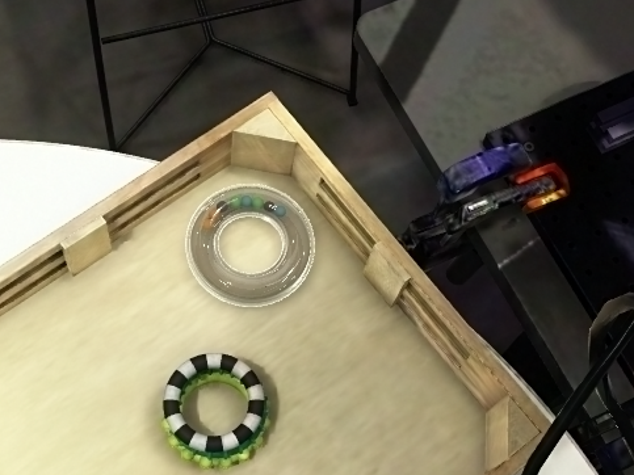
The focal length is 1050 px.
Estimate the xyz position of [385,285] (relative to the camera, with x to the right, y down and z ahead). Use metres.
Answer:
(0.044, 0.031, 0.672)

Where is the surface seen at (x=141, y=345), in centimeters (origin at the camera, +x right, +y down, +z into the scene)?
(-11.2, 6.9, 66.1)

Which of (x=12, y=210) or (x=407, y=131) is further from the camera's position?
(x=407, y=131)

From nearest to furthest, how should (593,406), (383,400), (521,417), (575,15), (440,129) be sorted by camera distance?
(521,417)
(383,400)
(593,406)
(440,129)
(575,15)

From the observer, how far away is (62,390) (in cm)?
64.5

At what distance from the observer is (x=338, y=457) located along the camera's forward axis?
64.8 centimetres

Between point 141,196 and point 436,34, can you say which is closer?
point 141,196

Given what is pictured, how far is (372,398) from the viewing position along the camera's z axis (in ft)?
2.18

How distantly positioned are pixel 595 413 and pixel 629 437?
1.382ft

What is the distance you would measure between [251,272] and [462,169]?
20.0 cm

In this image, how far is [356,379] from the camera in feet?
2.19

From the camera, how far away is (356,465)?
647mm

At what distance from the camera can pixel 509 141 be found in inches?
33.81

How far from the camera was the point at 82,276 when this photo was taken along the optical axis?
0.68 m

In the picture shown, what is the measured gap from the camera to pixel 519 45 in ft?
2.99

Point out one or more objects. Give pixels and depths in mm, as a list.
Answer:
- clear ring [273,205]: 685 mm
- chair [106,112]: 1788 mm
- striped ring [168,407]: 614 mm

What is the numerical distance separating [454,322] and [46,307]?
0.26 m

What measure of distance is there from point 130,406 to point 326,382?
0.12 meters
